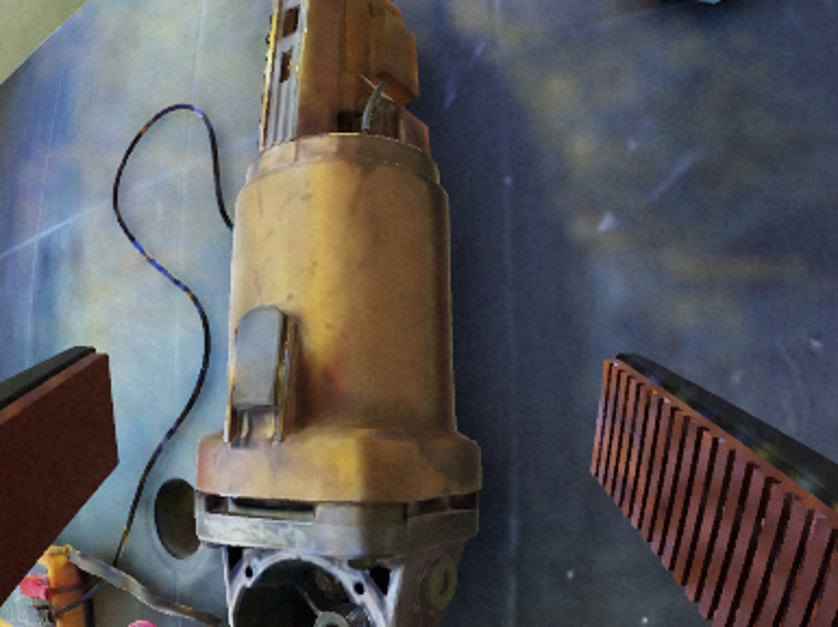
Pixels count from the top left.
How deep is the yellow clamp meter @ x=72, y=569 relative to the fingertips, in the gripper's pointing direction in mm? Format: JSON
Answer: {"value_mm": 186}
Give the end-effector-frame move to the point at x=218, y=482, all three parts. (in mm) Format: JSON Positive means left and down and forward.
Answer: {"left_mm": 39, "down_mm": 40, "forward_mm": 44}
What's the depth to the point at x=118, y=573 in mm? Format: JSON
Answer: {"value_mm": 319}
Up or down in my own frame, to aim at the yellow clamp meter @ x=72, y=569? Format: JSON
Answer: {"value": "down"}
